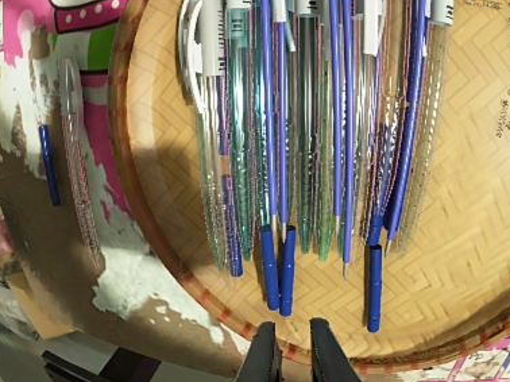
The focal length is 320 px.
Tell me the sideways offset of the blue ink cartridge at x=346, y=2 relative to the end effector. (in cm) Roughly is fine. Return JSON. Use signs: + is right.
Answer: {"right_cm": 2}
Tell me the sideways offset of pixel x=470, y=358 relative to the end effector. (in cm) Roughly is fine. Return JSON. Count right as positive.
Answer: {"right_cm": 13}
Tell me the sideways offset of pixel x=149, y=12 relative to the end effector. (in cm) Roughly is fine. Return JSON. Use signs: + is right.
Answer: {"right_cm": -6}
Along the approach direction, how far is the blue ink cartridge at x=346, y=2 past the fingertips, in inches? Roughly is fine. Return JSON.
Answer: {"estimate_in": 2}
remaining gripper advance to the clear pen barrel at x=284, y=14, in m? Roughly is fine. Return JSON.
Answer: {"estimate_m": 0.07}
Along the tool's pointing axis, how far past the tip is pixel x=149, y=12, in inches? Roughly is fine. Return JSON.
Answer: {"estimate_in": 3}
